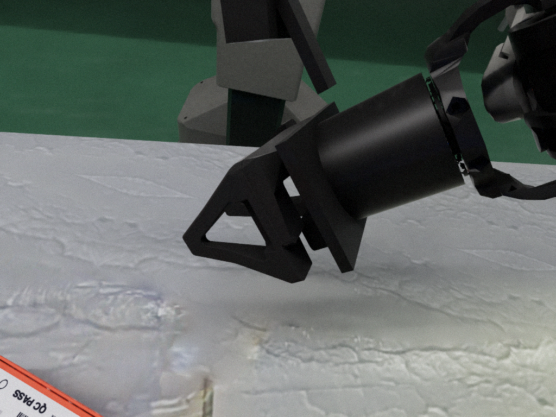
**Question:** So which is further, the red box at (25, 371) or point (450, 40)?
**Answer:** the red box at (25, 371)

**Question:** What distance separates point (276, 269) from the camera, in cm? A rough figure will do.
**Answer:** approx. 18 centimetres

**Question:** Quick check: how far is point (276, 269) from the red box at (25, 371), in cm? A rough figure will do.
**Answer:** approx. 19 centimetres

**Question:** How far off is point (273, 1) from point (450, 40), in cm? A rough figure will do.
**Answer:** approx. 8 centimetres

